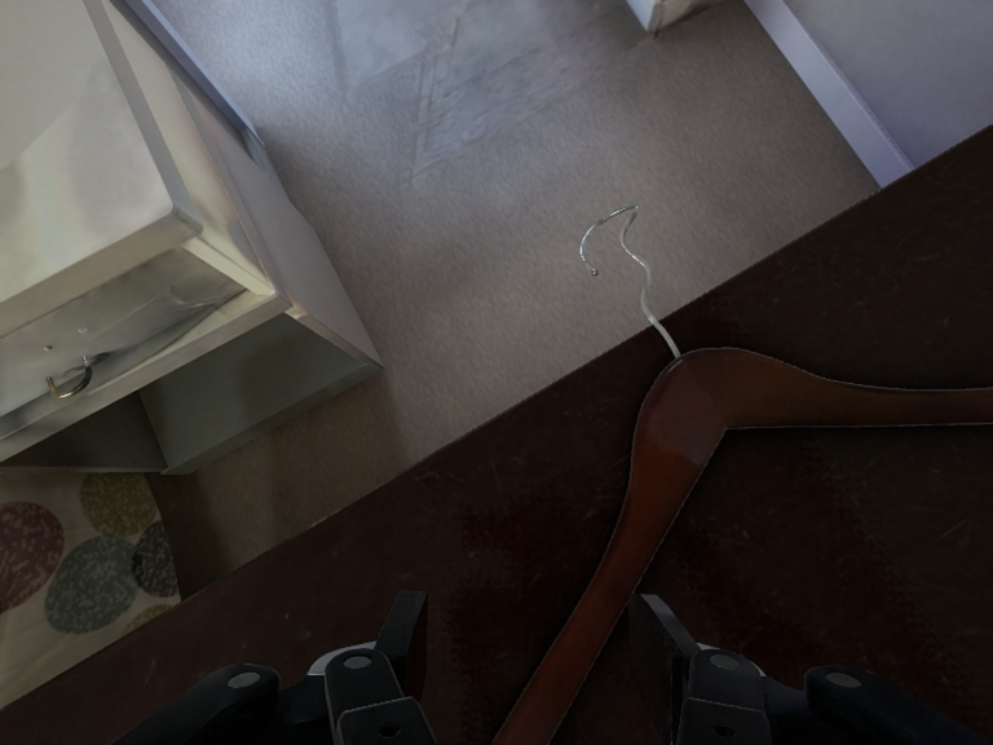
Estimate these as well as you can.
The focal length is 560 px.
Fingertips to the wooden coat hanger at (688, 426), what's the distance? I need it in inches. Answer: My estimate: 6.3 inches.
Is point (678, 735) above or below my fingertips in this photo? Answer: Point (678, 735) appears below the fingertips in the photo.
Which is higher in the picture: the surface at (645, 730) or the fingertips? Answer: The fingertips are higher in the picture.
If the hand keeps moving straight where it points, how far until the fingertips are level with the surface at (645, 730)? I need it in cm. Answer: Approx. 11.9 centimetres.
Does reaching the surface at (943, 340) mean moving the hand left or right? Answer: Right, as far as I can tell.
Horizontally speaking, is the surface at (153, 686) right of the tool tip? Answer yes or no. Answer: no
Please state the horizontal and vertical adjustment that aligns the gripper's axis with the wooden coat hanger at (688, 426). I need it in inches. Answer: The gripper should go 3.4 inches to the right and 1.8 inches up.
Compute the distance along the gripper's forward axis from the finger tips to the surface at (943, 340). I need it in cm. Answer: Looks like 13.7 centimetres.
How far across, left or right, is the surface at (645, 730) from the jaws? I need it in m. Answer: It comes to 0.063 metres to the right.
